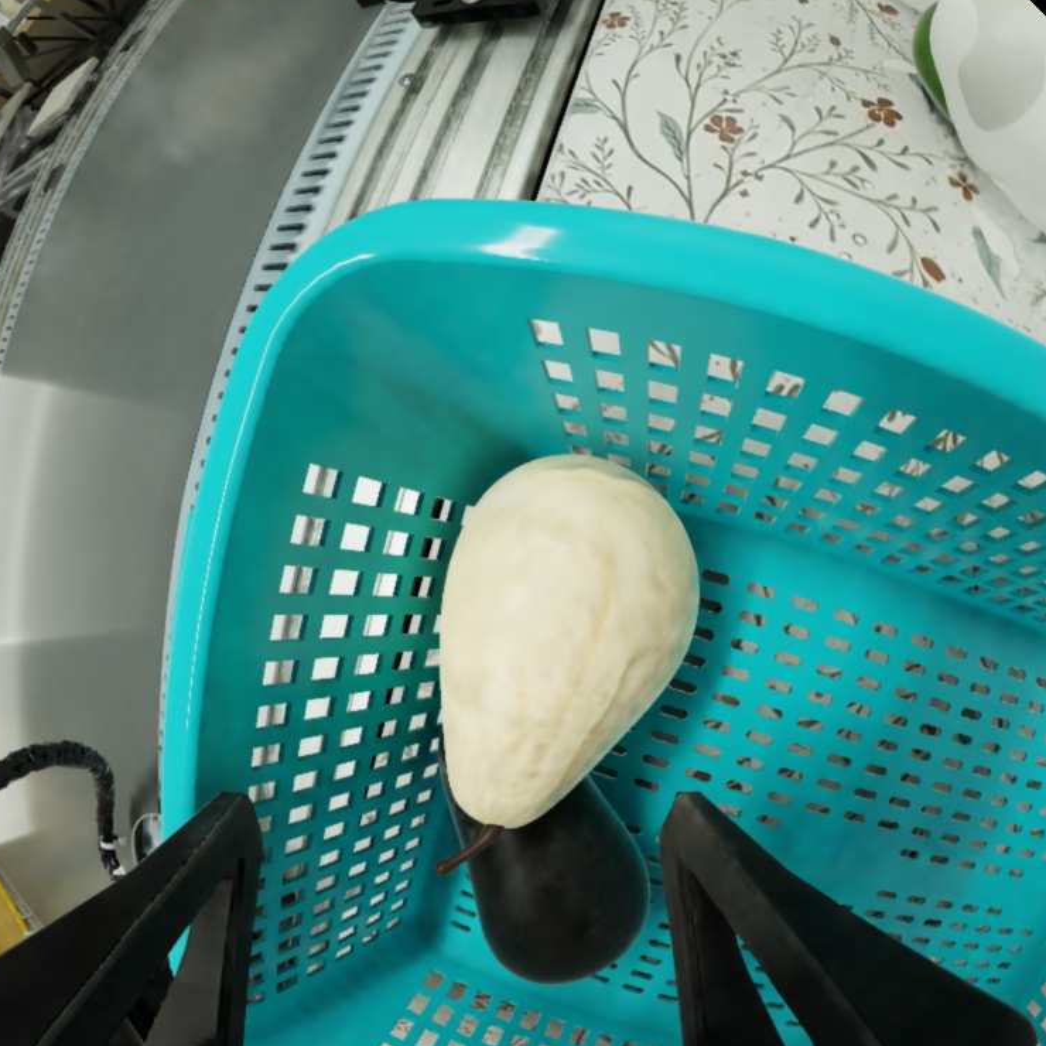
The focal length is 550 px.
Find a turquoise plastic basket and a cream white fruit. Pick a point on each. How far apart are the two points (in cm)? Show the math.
Turquoise plastic basket: at (371, 386), depth ≈ 10.7 cm
Cream white fruit: at (564, 652), depth ≈ 10.6 cm
Difference across the image ≈ 6.7 cm
Depth difference = 10.7 - 10.6 = 0.1 cm
Straight-line distance = sqrt(difference across the image^2 + depth difference^2) = sqrt(6.7^2 + 0.1^2) = 6.7 cm
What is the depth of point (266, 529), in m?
0.099
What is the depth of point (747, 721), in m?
0.156
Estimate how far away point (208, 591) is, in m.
0.093
